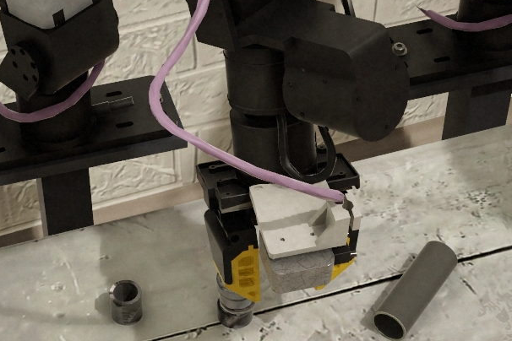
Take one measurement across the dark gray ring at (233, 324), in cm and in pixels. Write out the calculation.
True size ≈ 2.7 cm
Edge pixels: (217, 311), (250, 321)
Size in pixels = sqrt((250 - 217)^2 + (321 - 311)^2) = 34 px
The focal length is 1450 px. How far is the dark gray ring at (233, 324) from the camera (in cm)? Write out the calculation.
Distance = focal length * true size / size in pixels = 1450 * 2.7 / 34 = 115.1 cm
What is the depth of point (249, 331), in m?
1.107
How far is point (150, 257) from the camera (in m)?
1.161
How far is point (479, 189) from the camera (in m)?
1.207
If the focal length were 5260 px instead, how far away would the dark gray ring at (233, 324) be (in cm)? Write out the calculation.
Distance = focal length * true size / size in pixels = 5260 * 2.7 / 34 = 417.7 cm
